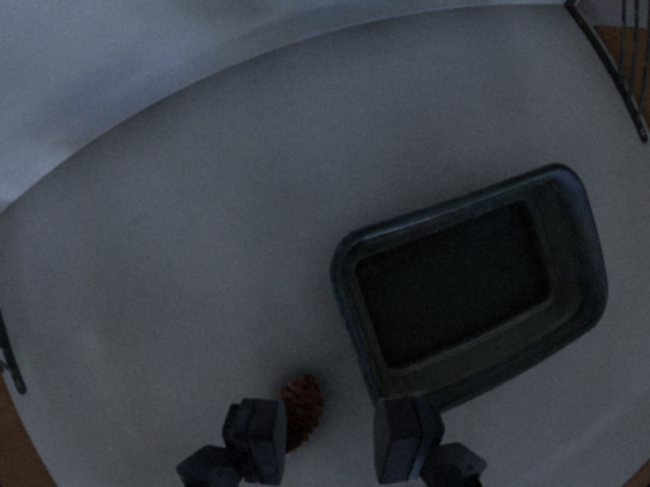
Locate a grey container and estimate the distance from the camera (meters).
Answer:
[413, 331], 0.210 meters

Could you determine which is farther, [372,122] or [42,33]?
[372,122]

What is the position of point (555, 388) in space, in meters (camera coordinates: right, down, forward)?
(0.201, 0.127, 0.209)

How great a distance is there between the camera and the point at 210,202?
0.711ft

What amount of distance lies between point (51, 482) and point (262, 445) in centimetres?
42.3

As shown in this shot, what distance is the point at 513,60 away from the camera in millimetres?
225

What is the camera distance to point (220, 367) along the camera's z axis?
21.0 cm

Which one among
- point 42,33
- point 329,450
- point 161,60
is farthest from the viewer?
point 329,450

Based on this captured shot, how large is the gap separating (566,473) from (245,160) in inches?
16.86

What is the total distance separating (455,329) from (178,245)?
207 mm

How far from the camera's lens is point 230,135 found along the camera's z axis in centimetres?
22.0

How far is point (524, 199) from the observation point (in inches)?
7.87

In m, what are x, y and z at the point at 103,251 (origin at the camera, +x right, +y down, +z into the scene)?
(-0.177, 0.007, 0.215)

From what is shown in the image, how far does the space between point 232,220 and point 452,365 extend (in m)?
0.175

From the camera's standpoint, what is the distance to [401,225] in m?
0.152

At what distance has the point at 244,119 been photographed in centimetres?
22.0

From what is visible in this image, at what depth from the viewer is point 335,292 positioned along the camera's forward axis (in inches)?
5.97
